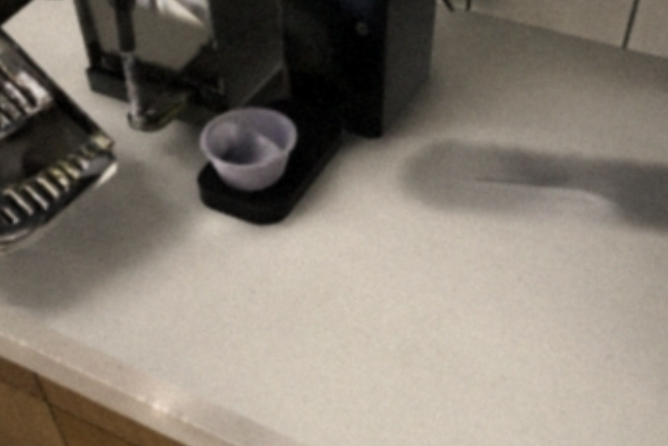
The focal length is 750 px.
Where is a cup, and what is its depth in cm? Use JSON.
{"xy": [268, 138], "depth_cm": 71.0}
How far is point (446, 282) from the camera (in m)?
0.629
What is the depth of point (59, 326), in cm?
58.2
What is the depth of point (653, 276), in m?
0.641
